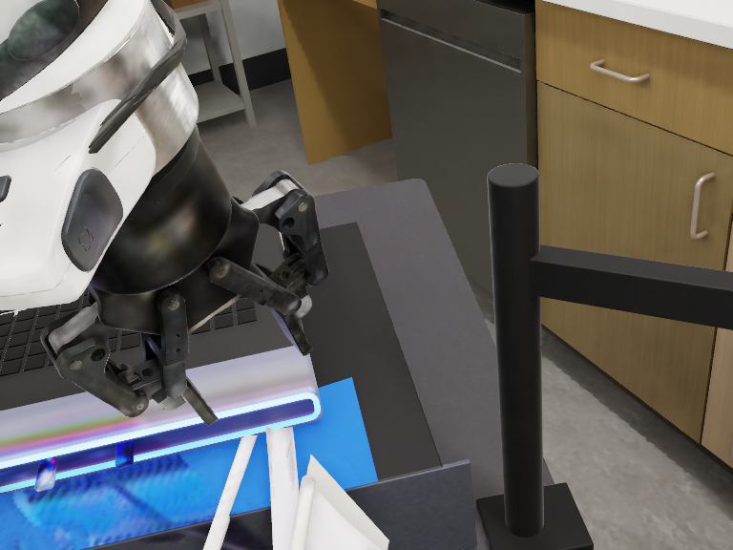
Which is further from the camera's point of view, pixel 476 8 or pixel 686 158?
pixel 476 8

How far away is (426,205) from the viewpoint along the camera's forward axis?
3.341 feet

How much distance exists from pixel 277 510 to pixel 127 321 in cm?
19.7

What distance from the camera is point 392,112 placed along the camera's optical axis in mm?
2049

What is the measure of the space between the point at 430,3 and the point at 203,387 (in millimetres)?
1323

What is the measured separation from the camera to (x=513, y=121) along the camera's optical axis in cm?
156.2

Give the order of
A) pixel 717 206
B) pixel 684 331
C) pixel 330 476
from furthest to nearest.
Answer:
pixel 684 331, pixel 717 206, pixel 330 476

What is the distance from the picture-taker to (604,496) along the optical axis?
4.979 ft

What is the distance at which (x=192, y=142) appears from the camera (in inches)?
12.05

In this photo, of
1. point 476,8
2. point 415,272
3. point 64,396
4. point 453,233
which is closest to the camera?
point 64,396

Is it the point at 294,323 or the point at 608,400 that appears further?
the point at 608,400

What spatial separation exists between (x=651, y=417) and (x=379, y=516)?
4.228ft

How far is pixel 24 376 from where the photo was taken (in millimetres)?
611

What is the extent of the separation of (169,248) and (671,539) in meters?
1.36

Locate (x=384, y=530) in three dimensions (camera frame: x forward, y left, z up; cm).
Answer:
(54.7, -1.2, -17.8)

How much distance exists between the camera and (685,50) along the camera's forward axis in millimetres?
1140

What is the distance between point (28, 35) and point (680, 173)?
46.26 inches

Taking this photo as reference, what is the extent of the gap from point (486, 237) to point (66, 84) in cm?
163.1

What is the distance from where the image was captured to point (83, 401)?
1.890ft

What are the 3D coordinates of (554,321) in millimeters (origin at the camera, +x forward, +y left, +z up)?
(1741, -416, -103)

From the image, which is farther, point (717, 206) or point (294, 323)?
point (717, 206)

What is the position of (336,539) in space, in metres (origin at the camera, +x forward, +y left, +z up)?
(0.461, 0.018, -0.155)

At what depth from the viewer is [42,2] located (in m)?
0.23
